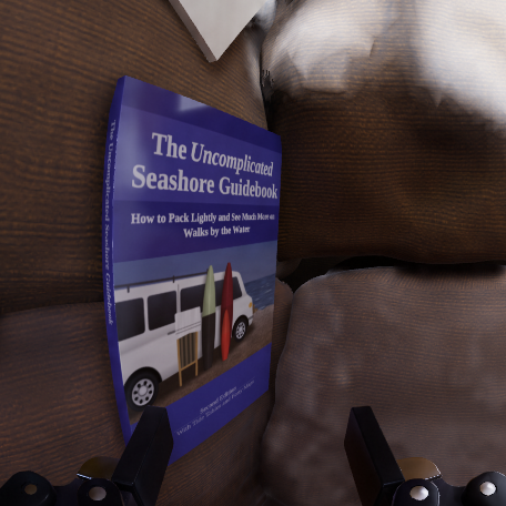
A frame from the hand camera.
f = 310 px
Q: which way to nudge the arm for the purple guidebook at pixel <202, 267>, left or right
A: left
Q: which way to nudge the arm for the point at <356, 222>, left or right
A: right
Q: which way to nudge the arm for the point at <98, 283>, left or right
A: left
Q: On the wrist camera, does the arm need to shift up or down to be pointed dead at the purple guidebook at pixel <202, 267>?
A: up
